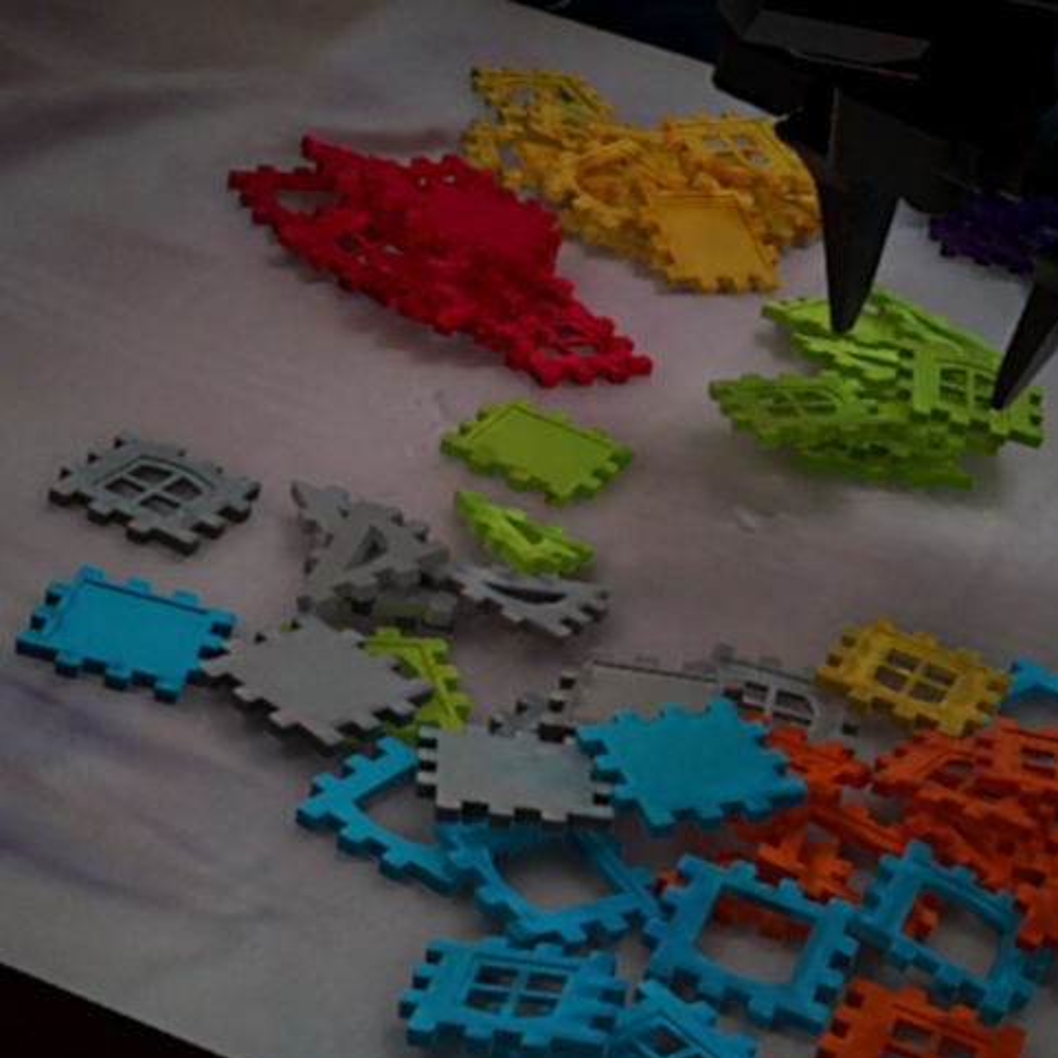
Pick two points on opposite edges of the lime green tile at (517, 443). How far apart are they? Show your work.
True span ≈ 5.5 cm
Edges: (463, 421), (612, 482)
Span in pixels = √((612 - 463)² + (482 - 421)²) = 161 px
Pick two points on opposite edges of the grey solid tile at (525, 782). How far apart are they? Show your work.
True span ≈ 5.4 cm
Edges: (415, 769), (609, 792)
Span in pixels = √((609 - 415)² + (792 - 769)²) = 195 px
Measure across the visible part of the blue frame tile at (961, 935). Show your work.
True span ≈ 5.4 cm
Edges: (867, 882), (1035, 978)
Span in pixels = √((1035 - 867)² + (978 - 882)²) = 193 px
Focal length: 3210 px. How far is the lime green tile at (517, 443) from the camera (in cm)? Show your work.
Depth = focal length · true span / span in pixels = 3210 · 5.5 / 161 = 109.7 cm
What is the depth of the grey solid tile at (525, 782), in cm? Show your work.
Depth = focal length · true span / span in pixels = 3210 · 5.4 / 195 = 88.9 cm
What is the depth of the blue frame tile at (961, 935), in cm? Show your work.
Depth = focal length · true span / span in pixels = 3210 · 5.4 / 193 = 89.8 cm
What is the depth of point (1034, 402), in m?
1.151
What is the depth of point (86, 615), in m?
0.926
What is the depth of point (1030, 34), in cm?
100.4
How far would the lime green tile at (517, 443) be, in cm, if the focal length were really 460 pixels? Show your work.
Depth = focal length · true span / span in pixels = 460 · 5.5 / 161 = 15.7 cm
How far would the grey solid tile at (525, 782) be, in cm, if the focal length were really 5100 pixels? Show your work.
Depth = focal length · true span / span in pixels = 5100 · 5.4 / 195 = 141.2 cm
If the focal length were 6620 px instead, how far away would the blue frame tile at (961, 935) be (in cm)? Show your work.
Depth = focal length · true span / span in pixels = 6620 · 5.4 / 193 = 185.2 cm
